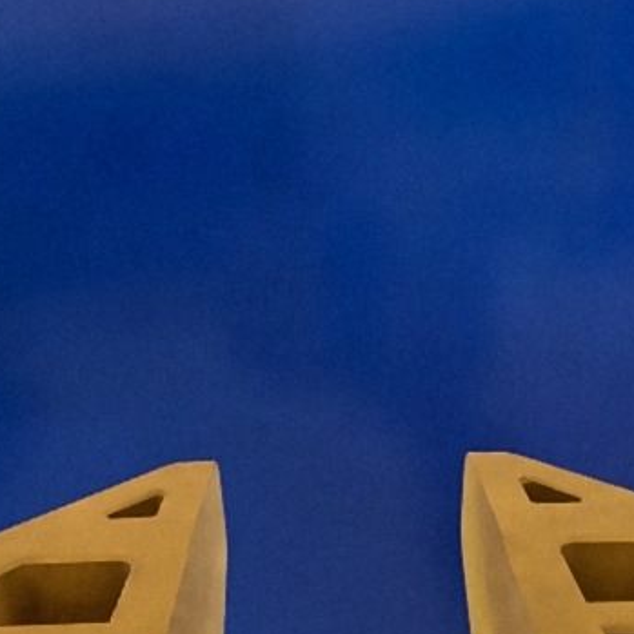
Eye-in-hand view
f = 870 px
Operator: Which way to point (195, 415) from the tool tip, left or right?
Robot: left
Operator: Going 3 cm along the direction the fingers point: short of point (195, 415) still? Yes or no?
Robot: yes
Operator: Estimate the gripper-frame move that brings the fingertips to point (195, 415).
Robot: left by 2.7 cm, then down by 4.5 cm, then forward by 6.3 cm
